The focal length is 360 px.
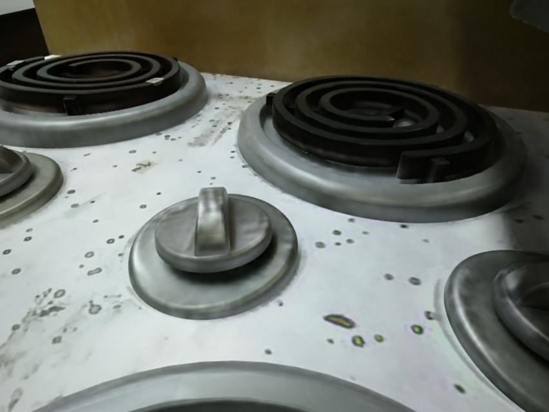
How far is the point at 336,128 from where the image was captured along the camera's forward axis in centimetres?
15.3

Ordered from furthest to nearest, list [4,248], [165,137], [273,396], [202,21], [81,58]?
[202,21], [81,58], [165,137], [4,248], [273,396]

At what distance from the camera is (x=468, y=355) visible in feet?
0.285

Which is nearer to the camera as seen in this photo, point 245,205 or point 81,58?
point 245,205

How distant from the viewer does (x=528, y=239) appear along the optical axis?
4.84 inches

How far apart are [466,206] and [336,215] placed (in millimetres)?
46

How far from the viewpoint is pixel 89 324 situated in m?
0.090

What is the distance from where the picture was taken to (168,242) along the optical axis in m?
0.099

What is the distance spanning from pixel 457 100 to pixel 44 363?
200mm

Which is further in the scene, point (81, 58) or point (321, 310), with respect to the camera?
point (81, 58)

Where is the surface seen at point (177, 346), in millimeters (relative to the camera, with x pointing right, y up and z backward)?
(-23, -34, -86)

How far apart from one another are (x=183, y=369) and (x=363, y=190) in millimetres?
85

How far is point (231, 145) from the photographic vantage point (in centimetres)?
17.4

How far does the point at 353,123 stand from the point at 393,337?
0.328 ft

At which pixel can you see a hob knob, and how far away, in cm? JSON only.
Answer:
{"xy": [195, 241], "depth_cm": 9.2}

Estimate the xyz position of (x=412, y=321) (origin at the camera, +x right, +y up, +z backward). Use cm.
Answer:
(3.6, -3.0, -9.4)

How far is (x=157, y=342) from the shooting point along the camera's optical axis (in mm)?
87

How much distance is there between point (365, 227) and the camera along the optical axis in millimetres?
126
